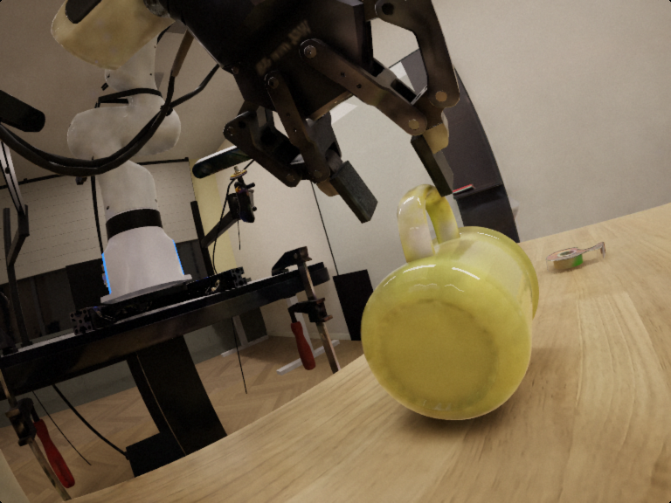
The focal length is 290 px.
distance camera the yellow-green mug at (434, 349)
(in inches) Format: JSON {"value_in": 4.6}
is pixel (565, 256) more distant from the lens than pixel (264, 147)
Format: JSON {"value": true}
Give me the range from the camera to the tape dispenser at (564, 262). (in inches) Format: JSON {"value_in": 10.6}
